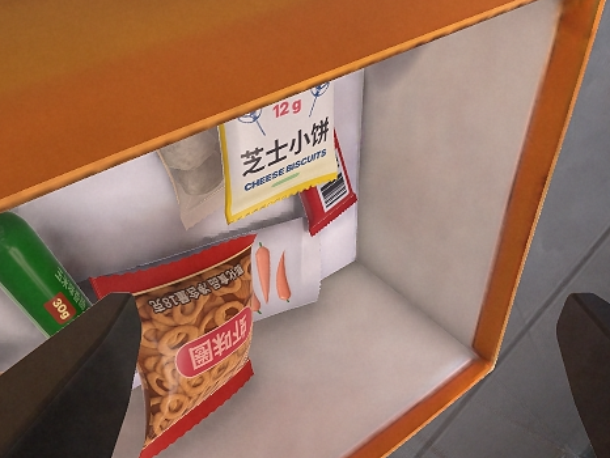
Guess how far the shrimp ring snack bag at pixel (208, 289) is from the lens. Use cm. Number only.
25.4
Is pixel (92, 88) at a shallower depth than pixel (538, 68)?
Yes
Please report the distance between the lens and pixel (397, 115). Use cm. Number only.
30.7
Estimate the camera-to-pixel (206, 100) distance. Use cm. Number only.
13.5
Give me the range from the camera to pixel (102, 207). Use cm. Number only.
25.6
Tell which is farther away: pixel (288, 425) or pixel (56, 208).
pixel (288, 425)
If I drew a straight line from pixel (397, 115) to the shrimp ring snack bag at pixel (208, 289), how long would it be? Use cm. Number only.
12.6
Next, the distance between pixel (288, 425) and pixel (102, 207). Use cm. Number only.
13.6
